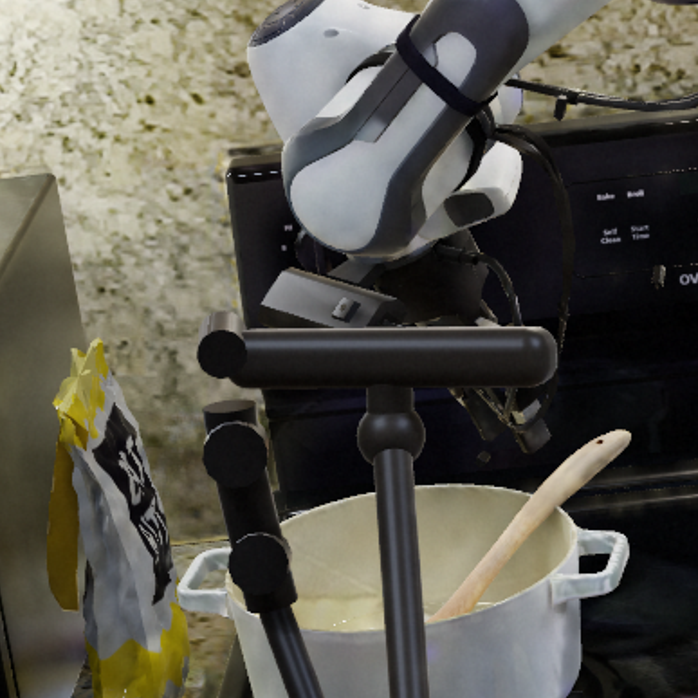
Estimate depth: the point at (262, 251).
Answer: 9.8 ft.
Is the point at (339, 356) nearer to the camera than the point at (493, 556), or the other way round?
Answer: The point at (339, 356).
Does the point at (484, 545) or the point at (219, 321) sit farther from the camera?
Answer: The point at (484, 545).
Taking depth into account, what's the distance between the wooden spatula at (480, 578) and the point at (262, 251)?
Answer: 1.4 ft.
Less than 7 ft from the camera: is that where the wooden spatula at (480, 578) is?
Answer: No.
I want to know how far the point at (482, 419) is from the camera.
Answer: 8.7 ft.
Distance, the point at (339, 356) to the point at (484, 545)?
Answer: 2.6 ft.
